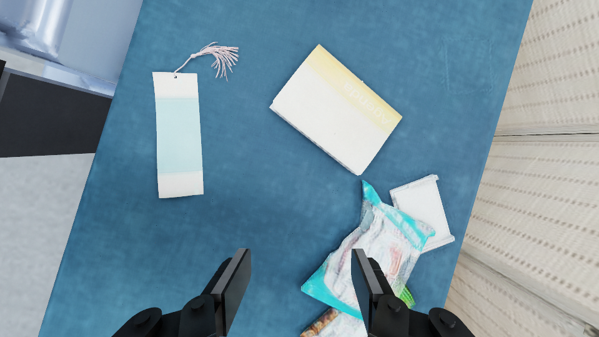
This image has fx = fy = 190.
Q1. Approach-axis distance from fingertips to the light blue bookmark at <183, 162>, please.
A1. ~20.3 cm

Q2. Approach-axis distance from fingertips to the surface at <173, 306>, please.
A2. ~18.9 cm

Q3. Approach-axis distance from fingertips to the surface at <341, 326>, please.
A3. ~19.2 cm

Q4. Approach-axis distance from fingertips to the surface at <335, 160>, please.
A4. ~24.2 cm

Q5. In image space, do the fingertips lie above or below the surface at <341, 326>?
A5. above

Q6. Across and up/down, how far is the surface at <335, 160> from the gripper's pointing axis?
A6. 5.4 cm right, 2.8 cm up

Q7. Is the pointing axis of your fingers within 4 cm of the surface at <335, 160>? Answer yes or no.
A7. no

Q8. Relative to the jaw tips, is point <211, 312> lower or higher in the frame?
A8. lower

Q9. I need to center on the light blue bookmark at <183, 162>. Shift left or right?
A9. left

